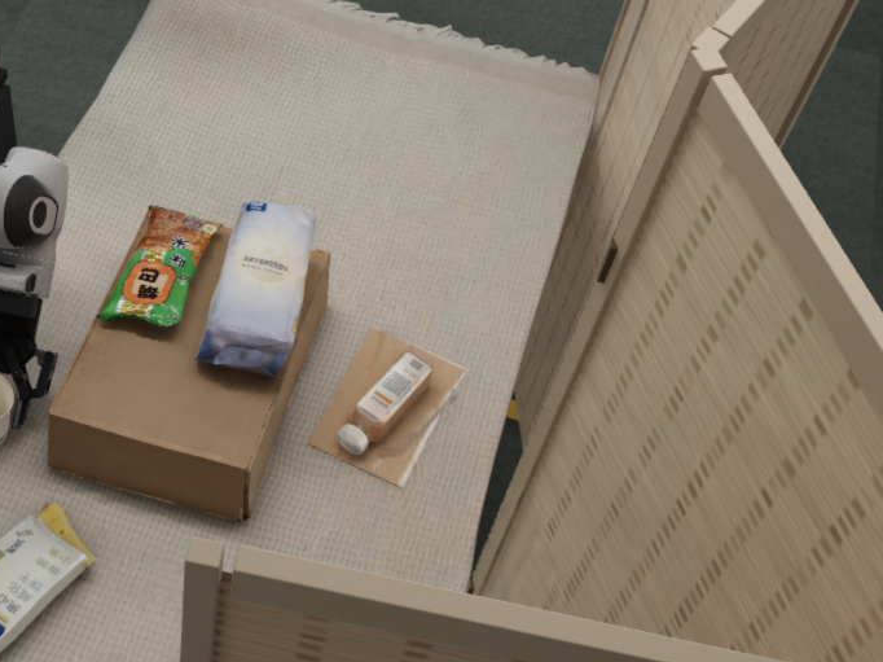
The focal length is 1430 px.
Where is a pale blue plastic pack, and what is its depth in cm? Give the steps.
Position in the image: (257, 341)
Endpoints: (238, 369), (286, 206)
Span in pixels = sqrt((286 - 238)^2 + (369 - 206)^2) = 170 px
Actual span ≈ 21.7 cm
Depth = focal length * actual span / span in pixels = 1430 * 21.7 / 170 = 182.5 cm
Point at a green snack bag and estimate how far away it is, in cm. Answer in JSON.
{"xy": [154, 258], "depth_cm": 183.3}
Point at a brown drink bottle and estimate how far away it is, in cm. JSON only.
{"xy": [376, 408], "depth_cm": 186.7}
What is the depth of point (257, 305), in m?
1.716
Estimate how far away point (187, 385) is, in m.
1.768
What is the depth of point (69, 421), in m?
1.724
